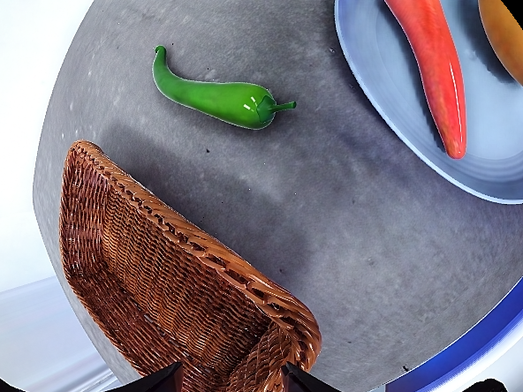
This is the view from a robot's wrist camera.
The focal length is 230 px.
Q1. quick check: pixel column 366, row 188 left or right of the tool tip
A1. Right for pixel column 366, row 188.

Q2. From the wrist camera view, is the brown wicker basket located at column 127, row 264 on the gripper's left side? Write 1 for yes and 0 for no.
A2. 1

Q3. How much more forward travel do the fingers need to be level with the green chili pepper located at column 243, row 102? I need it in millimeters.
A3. Around 29 millimetres forward.

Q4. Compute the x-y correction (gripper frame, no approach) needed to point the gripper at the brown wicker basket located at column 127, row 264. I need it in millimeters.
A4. The alignment correction needed for the brown wicker basket located at column 127, row 264 in the gripper's own frame is 128 millimetres left and 27 millimetres up.

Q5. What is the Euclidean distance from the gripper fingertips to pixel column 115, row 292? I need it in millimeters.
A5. The gap is 218 millimetres.

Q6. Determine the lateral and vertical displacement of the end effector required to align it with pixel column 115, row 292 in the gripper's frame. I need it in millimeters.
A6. The sideways and vertical offset from the gripper's axis to pixel column 115, row 292 is 149 millimetres left and 10 millimetres down.

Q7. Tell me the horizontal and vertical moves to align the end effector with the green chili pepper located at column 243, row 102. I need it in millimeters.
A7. 5 millimetres right and 142 millimetres up, then it's aligned.

